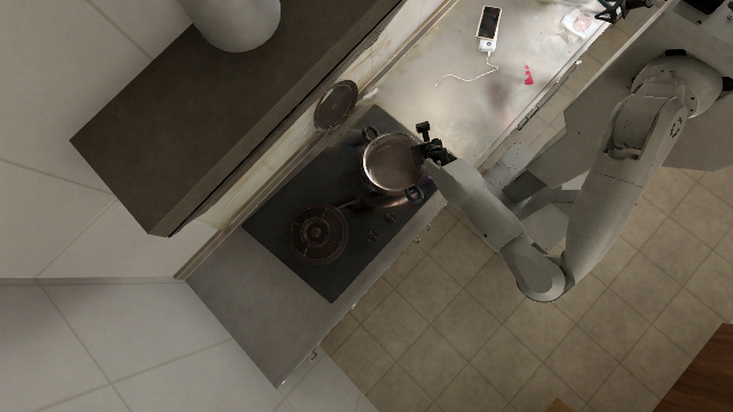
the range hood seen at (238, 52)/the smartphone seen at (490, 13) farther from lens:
The smartphone
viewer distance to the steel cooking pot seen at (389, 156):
1.4 metres
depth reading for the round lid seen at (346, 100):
1.4 metres
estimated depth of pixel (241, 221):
1.4 metres
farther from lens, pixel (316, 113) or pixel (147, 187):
Pixel (316, 113)
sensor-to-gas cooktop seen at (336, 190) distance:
1.4 metres
